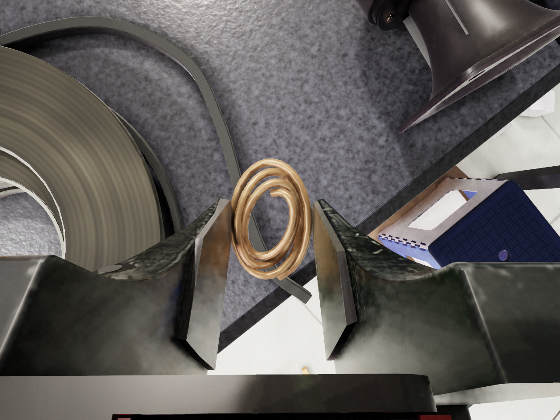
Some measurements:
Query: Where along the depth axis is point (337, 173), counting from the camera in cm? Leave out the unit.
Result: 22.9
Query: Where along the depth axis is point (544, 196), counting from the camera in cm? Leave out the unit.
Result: 110.4
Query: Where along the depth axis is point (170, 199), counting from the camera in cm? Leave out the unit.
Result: 21.7
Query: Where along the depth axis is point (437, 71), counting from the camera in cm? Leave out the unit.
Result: 18.4
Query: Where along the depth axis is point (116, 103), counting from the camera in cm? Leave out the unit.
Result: 22.5
